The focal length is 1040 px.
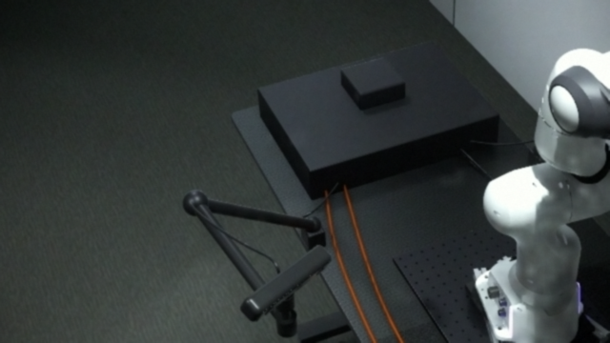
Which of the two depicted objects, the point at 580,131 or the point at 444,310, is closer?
the point at 580,131

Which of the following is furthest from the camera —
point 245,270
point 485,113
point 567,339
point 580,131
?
point 485,113

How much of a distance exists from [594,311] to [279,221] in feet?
2.11

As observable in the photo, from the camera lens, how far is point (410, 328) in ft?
6.74

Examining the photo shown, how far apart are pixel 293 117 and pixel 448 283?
580 millimetres

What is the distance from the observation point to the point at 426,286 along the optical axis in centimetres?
212.0

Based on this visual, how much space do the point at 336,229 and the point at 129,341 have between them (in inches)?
42.60

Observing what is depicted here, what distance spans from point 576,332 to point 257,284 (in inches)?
28.05

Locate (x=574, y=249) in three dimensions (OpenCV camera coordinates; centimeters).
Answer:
(47.1, 13.6, 181.9)

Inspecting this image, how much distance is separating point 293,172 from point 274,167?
4.9 centimetres

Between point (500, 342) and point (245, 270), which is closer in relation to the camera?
point (245, 270)

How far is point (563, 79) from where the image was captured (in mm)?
1448

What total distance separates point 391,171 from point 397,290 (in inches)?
14.00

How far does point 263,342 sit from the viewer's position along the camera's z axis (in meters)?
3.07

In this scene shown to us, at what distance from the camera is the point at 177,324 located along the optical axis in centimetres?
314.1

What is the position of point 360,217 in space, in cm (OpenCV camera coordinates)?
(12.4, 10.2, 230.6)

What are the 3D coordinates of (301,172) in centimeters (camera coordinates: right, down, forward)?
(-0.8, 0.3, 236.8)

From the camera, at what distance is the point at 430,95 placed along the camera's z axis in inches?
97.81

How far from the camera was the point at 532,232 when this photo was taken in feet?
5.72

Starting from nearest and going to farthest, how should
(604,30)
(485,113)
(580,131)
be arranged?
(580,131) < (485,113) < (604,30)

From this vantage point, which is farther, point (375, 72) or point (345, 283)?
point (375, 72)

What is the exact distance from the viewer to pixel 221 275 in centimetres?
328.3

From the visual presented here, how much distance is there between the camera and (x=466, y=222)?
2.27m
